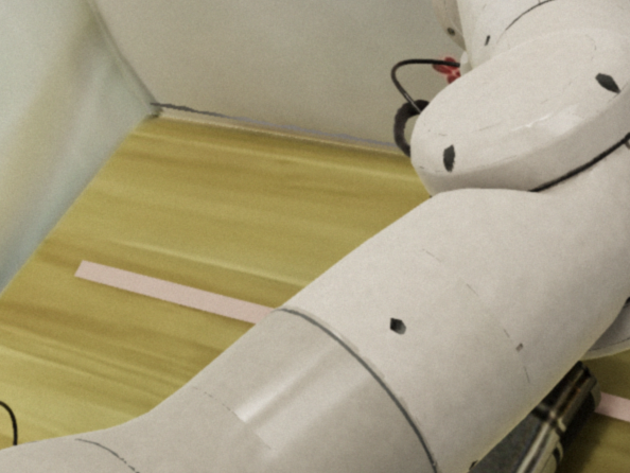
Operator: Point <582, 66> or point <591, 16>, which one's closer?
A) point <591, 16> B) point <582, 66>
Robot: B)
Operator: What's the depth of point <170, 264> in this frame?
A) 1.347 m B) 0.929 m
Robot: A)
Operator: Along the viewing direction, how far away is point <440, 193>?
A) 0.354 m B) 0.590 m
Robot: B)
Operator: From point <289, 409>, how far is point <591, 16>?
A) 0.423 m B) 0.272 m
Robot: B)
